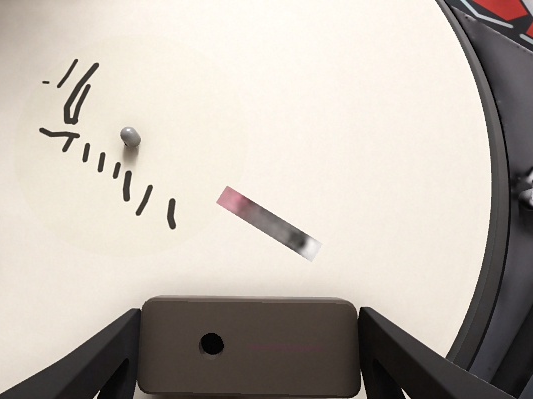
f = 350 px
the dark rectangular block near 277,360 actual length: 68 mm.
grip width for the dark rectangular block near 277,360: 29 mm.
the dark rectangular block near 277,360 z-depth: 106 mm.
